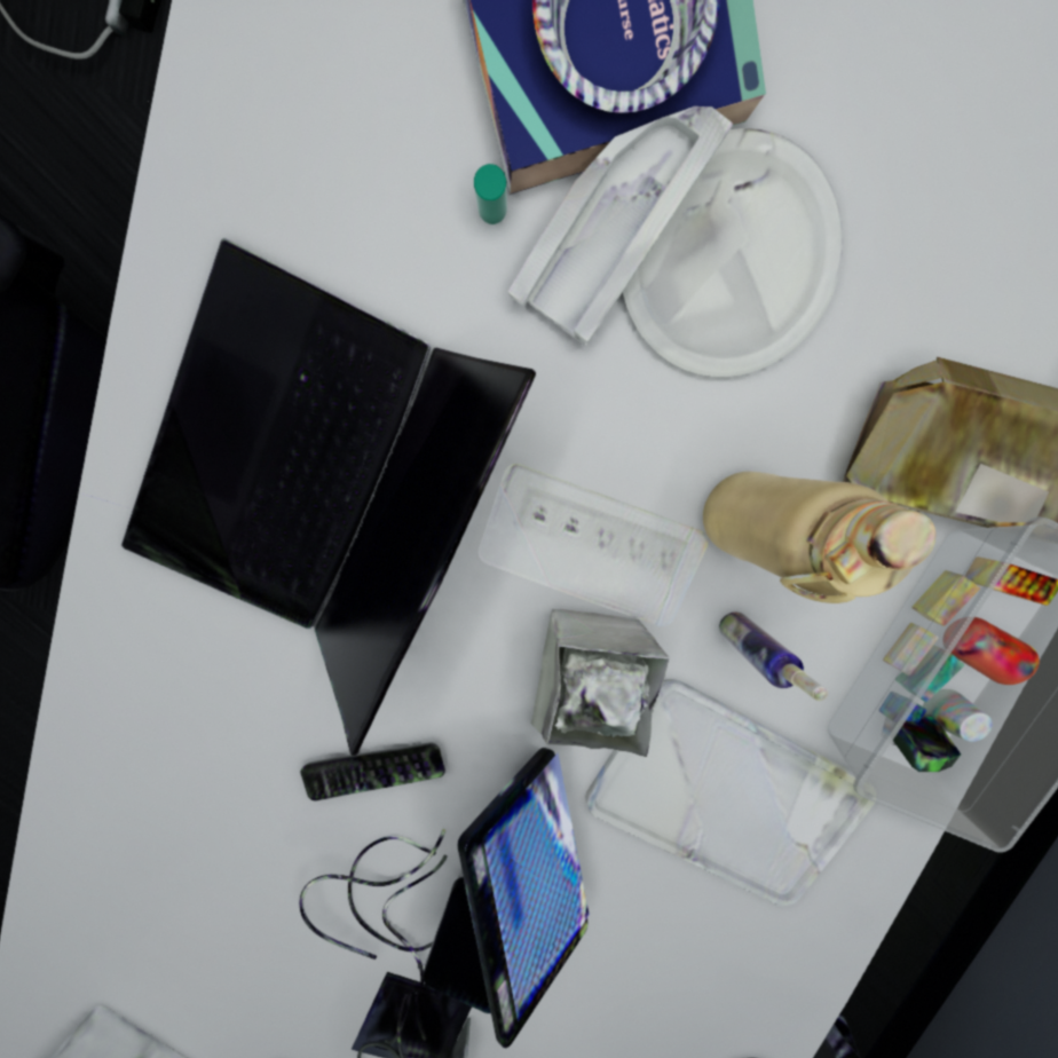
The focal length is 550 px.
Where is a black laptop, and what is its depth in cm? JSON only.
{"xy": [279, 394], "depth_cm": 58.3}
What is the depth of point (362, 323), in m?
0.567
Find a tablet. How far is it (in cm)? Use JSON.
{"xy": [510, 857], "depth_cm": 56.3}
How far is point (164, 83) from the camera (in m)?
0.527
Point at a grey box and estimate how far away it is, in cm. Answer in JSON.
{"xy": [578, 671], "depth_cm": 53.7}
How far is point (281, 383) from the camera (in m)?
0.581
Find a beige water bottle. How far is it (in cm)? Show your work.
Position in the image: (814, 530)
Endpoints: (788, 589), (839, 482)
Apparent span = √((839 - 788)² + (589 - 482)²) = 119 px
Actual span ≈ 9.2 cm
Distance from the camera = focal length × actual span / apparent span = 550 × 9.2 / 119 = 42.5 cm
